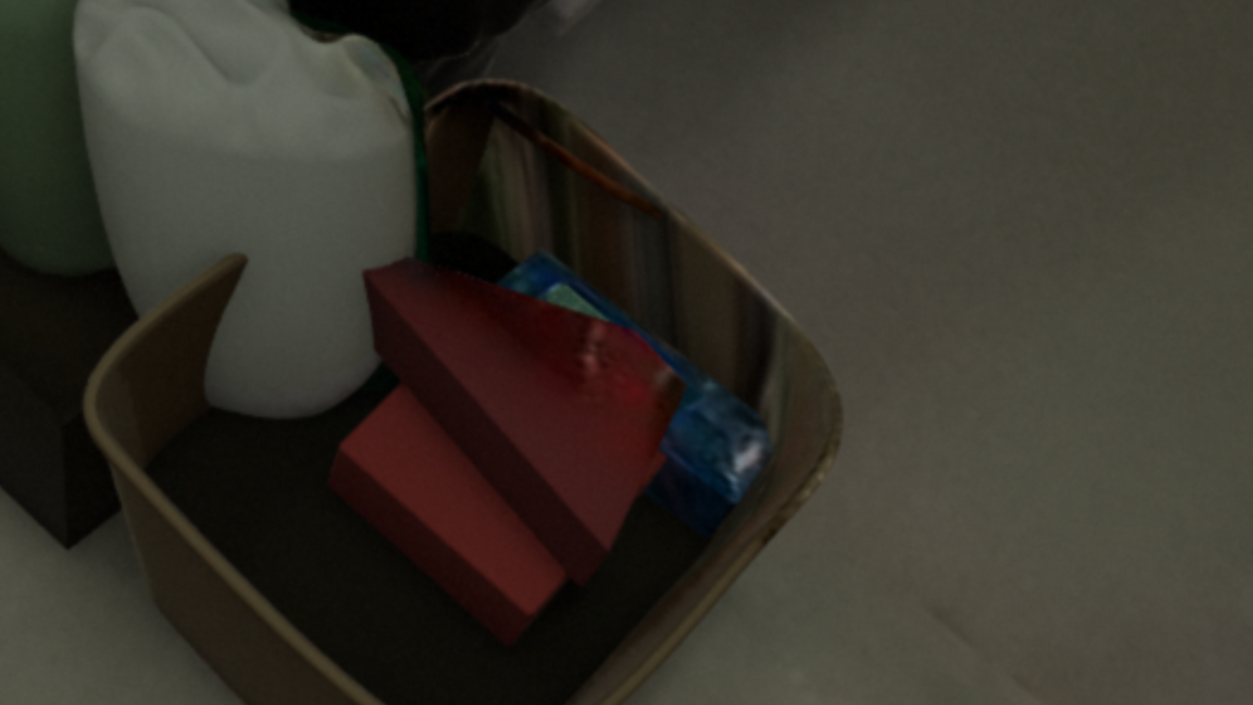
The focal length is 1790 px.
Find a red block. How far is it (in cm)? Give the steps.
Location: (558, 444)
Endpoints: (455, 444), (600, 319)
Size in the image = sqrt((600 - 455)**2 + (444 - 319)**2) = 191 px
Real size ~ 8.7 cm
Depth = focal length * real size / size in the image = 1790 * 8.7 / 191 = 81.5 cm
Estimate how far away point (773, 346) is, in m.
0.817
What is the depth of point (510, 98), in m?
0.845
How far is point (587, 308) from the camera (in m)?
0.858
